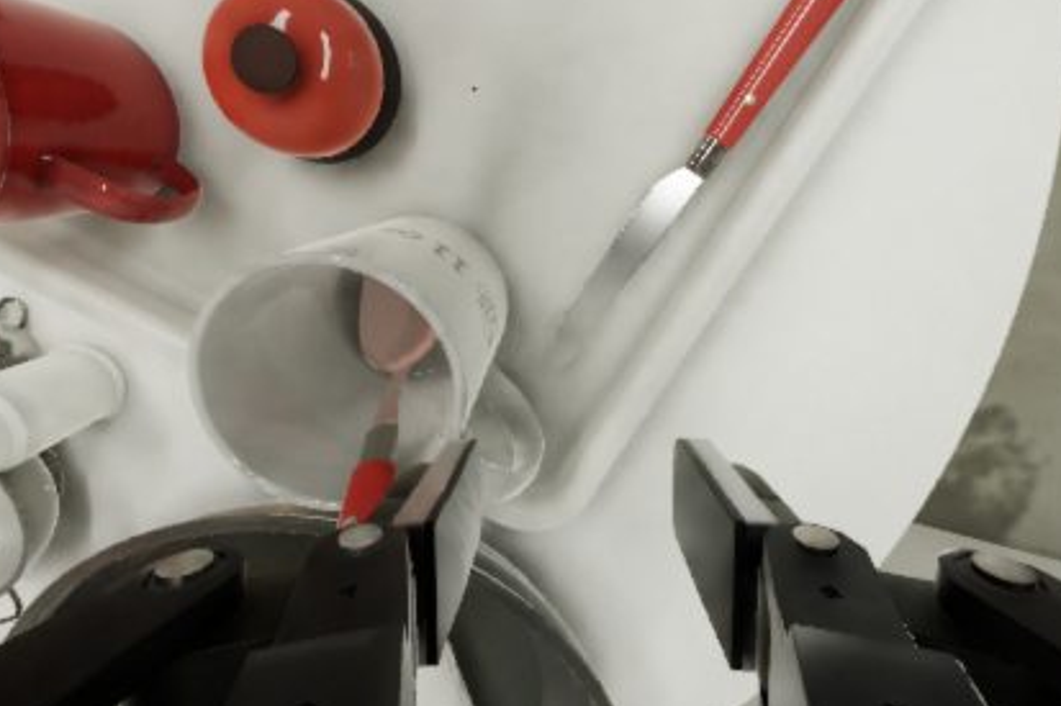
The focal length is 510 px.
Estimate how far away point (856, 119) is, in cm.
22.2
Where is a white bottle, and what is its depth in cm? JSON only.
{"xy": [11, 409], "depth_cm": 20.9}
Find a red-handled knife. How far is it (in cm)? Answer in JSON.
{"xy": [574, 329], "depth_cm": 23.9}
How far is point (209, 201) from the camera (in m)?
0.231
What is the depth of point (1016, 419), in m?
1.035
